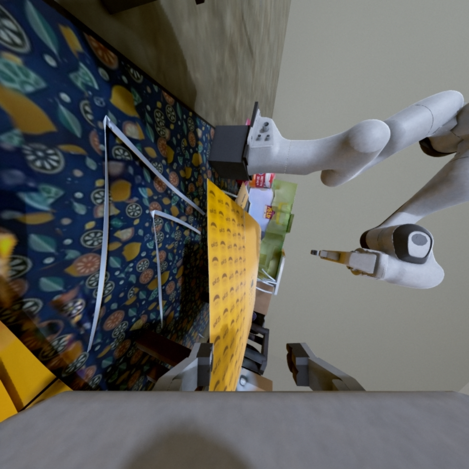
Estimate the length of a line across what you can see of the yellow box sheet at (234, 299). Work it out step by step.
Real size: about 39.6 cm
Edge pixels: (233, 201), (235, 389)
Apparent size = sqrt((235 - 233)^2 + (389 - 201)^2) = 188 px
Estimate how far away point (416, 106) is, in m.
0.398
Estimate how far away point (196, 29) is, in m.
0.355
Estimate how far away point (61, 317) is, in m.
0.211
